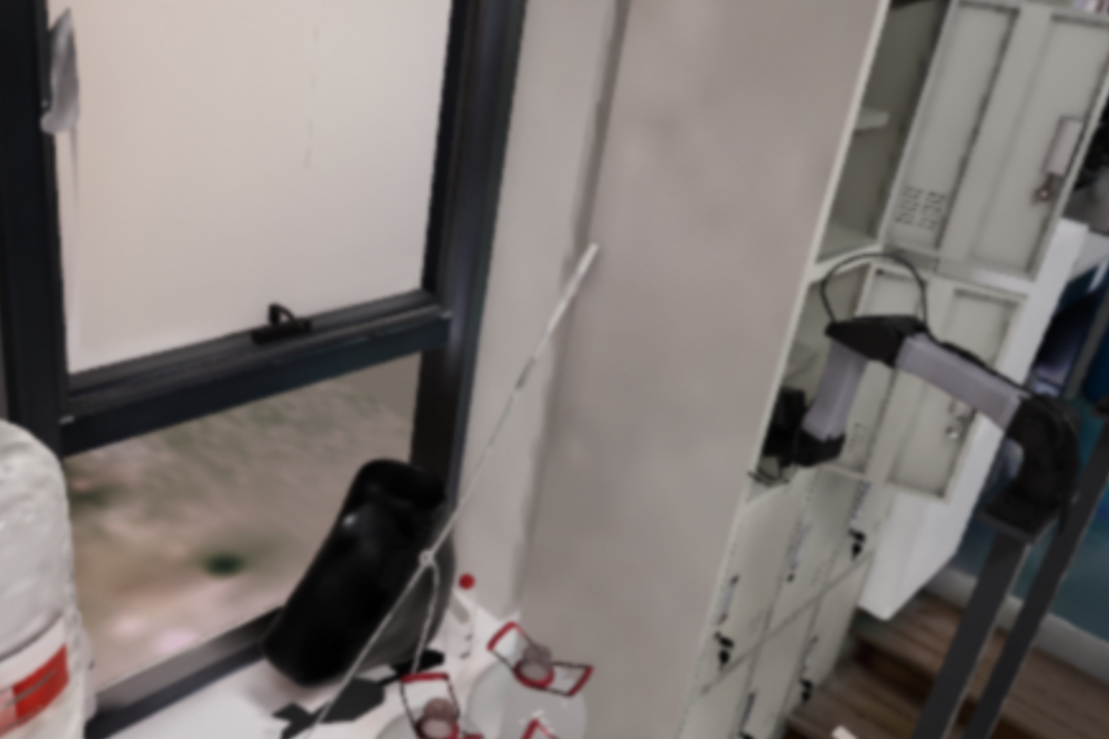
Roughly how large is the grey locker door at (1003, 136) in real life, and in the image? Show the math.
Physical size ≈ 41.8 cm
Edges: (964, 263), (1045, 5)
Apparent size = √((1045 − 964)² + (263 − 5)²) = 270 px
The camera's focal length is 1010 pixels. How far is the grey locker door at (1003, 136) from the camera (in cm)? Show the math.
Distance from the camera = focal length × physical size / apparent size = 1010 × 41.8 / 270 = 156.4 cm
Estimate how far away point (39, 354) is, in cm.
141.5
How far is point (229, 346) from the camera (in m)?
1.75
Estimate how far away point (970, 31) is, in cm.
161.6
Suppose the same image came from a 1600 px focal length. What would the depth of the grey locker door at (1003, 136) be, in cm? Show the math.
Distance from the camera = focal length × physical size / apparent size = 1600 × 41.8 / 270 = 247.7 cm
